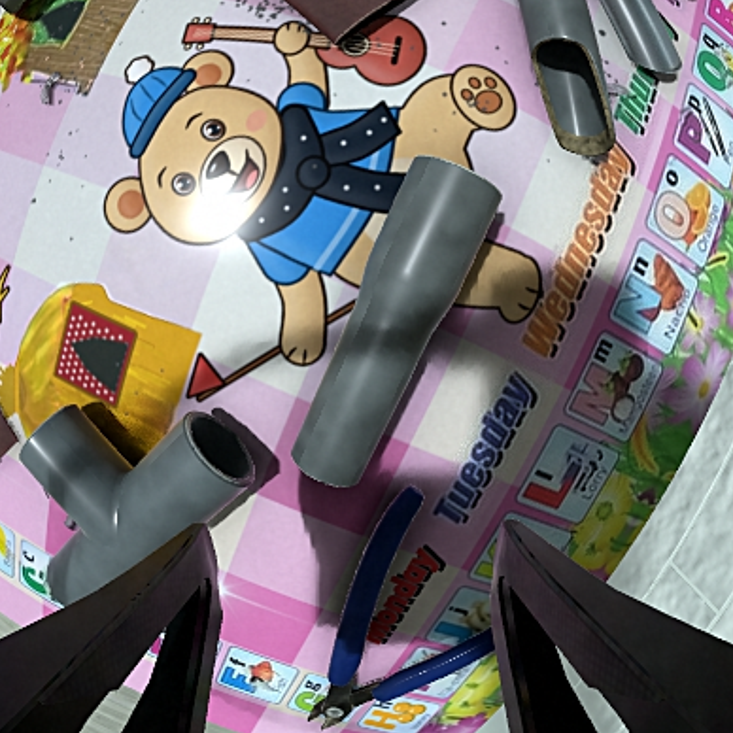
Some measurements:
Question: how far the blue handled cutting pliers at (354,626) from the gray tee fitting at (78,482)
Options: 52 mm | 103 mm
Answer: 103 mm

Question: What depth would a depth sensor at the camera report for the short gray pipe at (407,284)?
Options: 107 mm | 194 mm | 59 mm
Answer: 107 mm

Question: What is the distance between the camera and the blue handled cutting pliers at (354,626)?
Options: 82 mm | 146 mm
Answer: 146 mm

